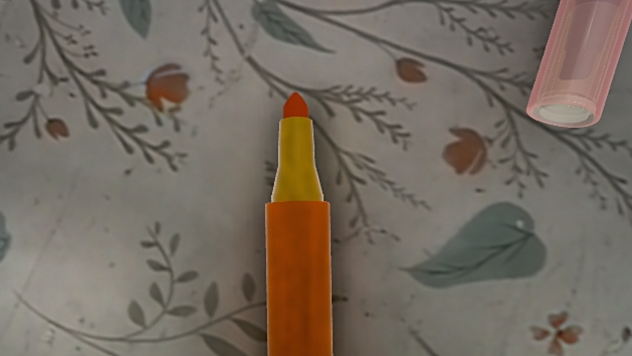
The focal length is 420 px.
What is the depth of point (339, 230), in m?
0.11
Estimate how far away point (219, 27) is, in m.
0.11
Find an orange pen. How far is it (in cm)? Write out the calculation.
Position in the image: (309, 248)
Endpoints: (267, 316), (331, 315)
Span in pixels = sqrt((331 - 267)**2 + (316 - 315)**2) = 64 px
Physical span ~ 1.4 cm
Distance from the camera = focal length * physical span / span in pixels = 420 * 1.4 / 64 = 9.2 cm
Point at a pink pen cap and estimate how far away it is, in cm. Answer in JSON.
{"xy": [592, 38], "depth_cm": 8.9}
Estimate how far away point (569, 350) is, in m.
0.10
